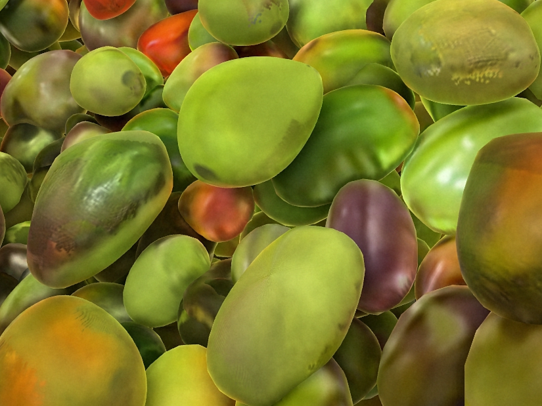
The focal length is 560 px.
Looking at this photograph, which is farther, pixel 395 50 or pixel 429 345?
pixel 395 50

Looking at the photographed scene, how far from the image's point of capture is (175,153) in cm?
24.5

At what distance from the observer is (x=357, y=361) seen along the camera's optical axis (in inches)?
6.78

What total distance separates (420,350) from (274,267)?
4.7 cm

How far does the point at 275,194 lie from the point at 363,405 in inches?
3.69

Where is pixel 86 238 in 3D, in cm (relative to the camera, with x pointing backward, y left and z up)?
(-19.7, 6.4, -1.2)

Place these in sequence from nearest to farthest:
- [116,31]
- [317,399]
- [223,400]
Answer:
[317,399] → [223,400] → [116,31]

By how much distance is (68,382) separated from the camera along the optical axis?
148 millimetres

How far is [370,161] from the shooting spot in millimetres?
198

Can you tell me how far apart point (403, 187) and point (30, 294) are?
0.502 ft

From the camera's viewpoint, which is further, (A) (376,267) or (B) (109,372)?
(A) (376,267)

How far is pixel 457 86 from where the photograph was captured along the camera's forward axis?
0.174 m

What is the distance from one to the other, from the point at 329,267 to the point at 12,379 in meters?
0.089

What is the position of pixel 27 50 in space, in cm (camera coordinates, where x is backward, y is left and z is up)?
(-30.5, 13.4, 8.4)

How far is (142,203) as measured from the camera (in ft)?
0.671

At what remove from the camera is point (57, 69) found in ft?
0.945

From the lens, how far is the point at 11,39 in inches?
11.73

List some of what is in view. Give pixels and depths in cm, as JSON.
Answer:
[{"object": "round orange-green fruit", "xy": [96, 387], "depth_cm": 14.9}, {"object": "glossy green oval fruit", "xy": [89, 210], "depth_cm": 19.7}, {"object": "small light green fruit", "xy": [115, 79], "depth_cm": 24.5}]
